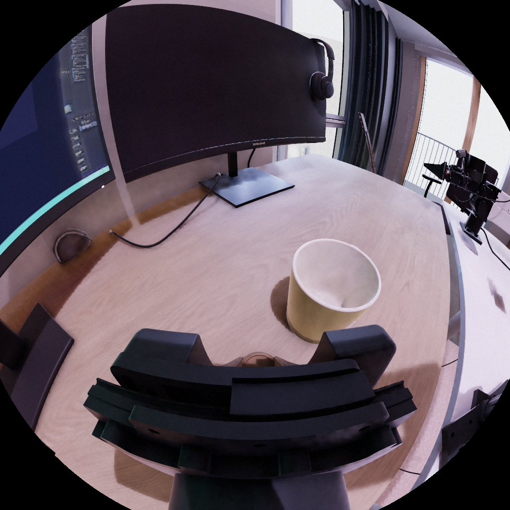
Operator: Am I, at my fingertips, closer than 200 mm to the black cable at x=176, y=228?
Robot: nope
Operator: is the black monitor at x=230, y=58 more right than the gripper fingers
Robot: nope
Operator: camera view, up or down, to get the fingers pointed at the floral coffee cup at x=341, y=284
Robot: up
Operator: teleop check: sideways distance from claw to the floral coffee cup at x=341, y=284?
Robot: right: 95 mm
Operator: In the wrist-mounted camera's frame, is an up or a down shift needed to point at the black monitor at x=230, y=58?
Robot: up
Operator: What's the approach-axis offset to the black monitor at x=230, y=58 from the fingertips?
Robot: 222 mm
